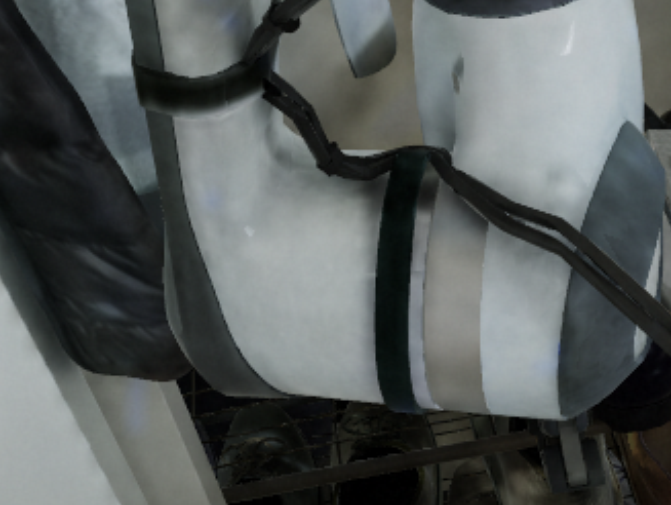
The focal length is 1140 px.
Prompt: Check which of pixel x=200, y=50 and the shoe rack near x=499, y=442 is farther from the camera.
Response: shoe rack near x=499, y=442

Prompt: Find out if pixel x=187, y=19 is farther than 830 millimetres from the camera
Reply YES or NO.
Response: NO

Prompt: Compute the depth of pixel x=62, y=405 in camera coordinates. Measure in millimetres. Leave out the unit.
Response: 524

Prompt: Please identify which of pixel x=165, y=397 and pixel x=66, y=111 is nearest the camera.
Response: pixel x=66, y=111

